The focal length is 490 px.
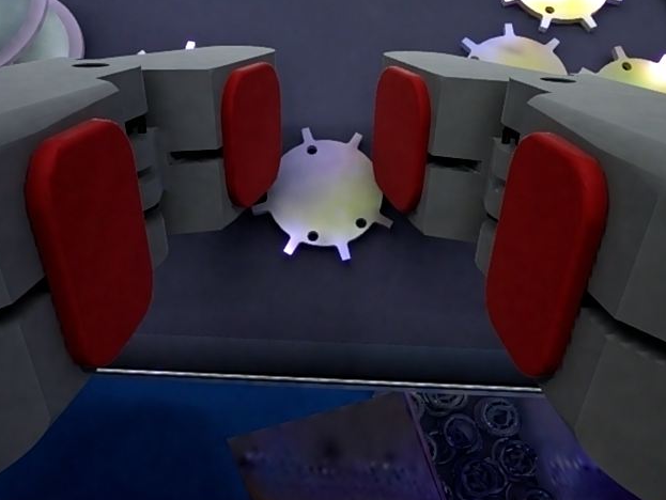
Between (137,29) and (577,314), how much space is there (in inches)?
6.62

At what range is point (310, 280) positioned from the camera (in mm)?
141

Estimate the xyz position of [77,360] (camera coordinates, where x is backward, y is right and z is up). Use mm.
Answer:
(-62, -32, -14)

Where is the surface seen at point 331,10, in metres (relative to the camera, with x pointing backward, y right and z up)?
(-0.171, 0.000, 0.084)

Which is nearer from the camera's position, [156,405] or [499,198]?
[499,198]

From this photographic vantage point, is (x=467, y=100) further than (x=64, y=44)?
No

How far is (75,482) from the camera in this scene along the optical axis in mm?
805

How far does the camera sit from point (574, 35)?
169 mm

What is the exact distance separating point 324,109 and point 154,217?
0.079 m

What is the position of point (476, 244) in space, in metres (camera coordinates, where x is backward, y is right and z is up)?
(-0.145, 0.042, 0.002)

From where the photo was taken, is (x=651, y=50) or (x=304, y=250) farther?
(x=651, y=50)

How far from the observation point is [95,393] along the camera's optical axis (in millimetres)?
849

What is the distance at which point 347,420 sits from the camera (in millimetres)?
458

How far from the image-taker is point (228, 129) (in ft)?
0.332

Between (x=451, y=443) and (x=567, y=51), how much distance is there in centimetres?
69.7

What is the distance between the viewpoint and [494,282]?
0.076 metres

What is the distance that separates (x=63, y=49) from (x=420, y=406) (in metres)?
0.733

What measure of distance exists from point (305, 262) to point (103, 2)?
119mm

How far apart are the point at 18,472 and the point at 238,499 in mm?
368

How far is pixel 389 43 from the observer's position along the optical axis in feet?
0.549

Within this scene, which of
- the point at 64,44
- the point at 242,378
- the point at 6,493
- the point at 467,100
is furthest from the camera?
the point at 6,493

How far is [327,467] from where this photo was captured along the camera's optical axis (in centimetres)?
42.9

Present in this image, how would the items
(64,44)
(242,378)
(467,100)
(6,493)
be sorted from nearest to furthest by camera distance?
1. (467,100)
2. (242,378)
3. (64,44)
4. (6,493)
